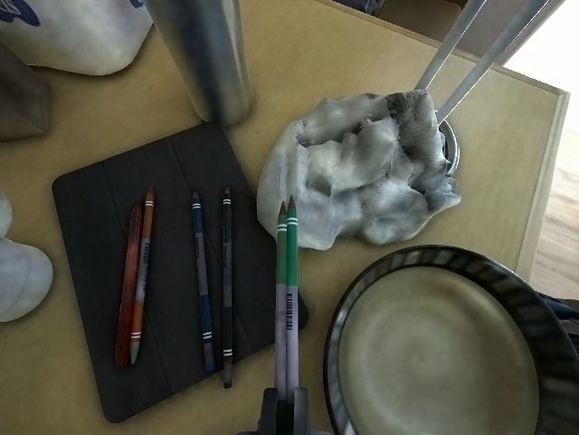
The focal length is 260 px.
### Does the red pen at pixel x=125, y=323 appear deeper in the image than the light green pencil at pixel x=278, y=378?
Yes

### Does pixel x=157, y=113 appear deeper in the image than the steel tumbler at pixel x=212, y=26?
Yes

### Pixel x=359, y=354 — depth? I need it in mm.
237

### I need to know if the white crumpled cloth at pixel x=338, y=150 is closer than 100 millimeters to the camera.
No

### How far is the black tablet case at pixel x=166, y=352 from where the picture was taken? I need it in mm.
238

### I'm checking: pixel x=229, y=405 further than 200 millimeters from the camera?
Yes

### Could you estimate how far pixel x=441, y=289 is from the camera? I need it in mm.
250

### How far back from the lens is the black pencil at pixel x=226, y=227? I need it in mm.
267

